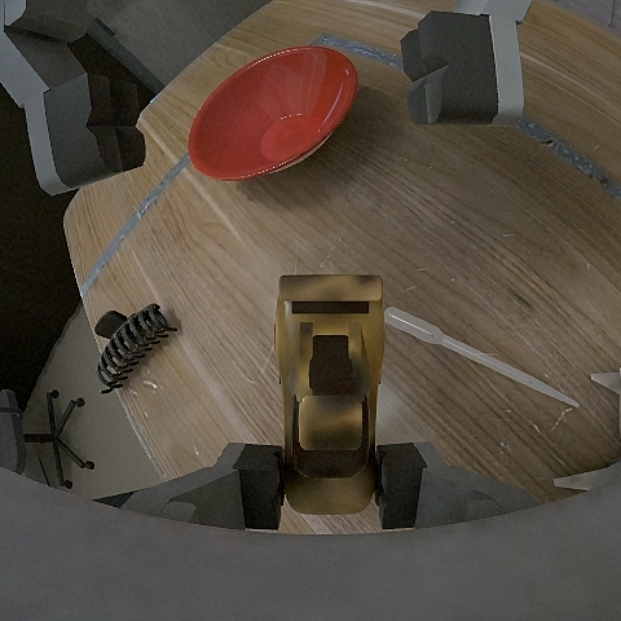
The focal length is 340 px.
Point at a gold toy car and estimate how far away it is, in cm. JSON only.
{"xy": [333, 417], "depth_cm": 6.8}
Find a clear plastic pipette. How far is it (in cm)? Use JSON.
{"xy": [397, 321], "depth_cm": 22.0}
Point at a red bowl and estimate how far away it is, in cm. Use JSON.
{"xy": [254, 127], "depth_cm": 30.4}
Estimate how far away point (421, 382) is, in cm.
21.8
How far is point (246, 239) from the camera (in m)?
0.292
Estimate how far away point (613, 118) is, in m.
0.195
